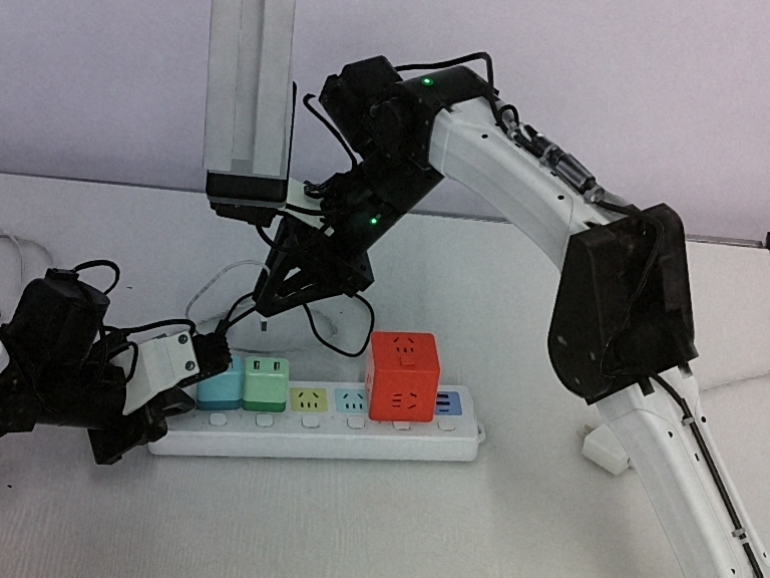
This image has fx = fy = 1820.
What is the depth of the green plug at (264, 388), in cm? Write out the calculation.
Physical size ≈ 5.0 cm
Edges: (263, 411), (266, 357)
Apparent size = √((266 − 263)² + (411 − 357)²) = 54 px
Depth = focal length × physical size / apparent size = 1820 × 5.0 / 54 = 168.5 cm
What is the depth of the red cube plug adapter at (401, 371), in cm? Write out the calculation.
Physical size ≈ 8.2 cm
Edges: (400, 421), (403, 332)
Apparent size = √((403 − 400)² + (421 − 332)²) = 89 px
Depth = focal length × physical size / apparent size = 1820 × 8.2 / 89 = 167.7 cm
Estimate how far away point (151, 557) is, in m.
1.538
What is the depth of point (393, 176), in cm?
149.4
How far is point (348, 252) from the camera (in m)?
1.524
